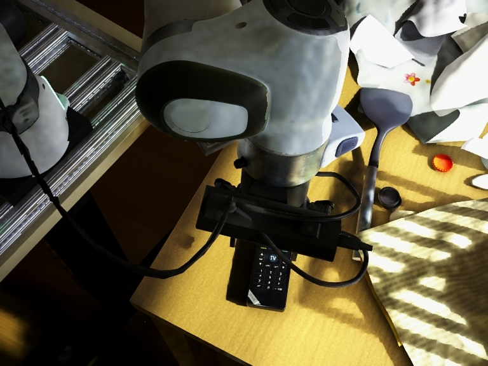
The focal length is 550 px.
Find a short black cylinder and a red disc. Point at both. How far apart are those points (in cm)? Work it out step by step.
Short black cylinder: pixel (385, 197), depth ≈ 84.7 cm
Red disc: pixel (446, 164), depth ≈ 88.2 cm
Gap in the image plane ≈ 11.8 cm
Depth gap = 88.2 - 84.7 = 3.5 cm
Straight-line distance = √(gap in the image plane² + depth gap²) = √(11.8² + 3.5²) = 12.3 cm
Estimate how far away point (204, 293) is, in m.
0.79
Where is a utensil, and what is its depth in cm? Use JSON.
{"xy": [385, 101], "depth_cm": 92.8}
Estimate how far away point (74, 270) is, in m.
1.10
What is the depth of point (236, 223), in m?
0.51
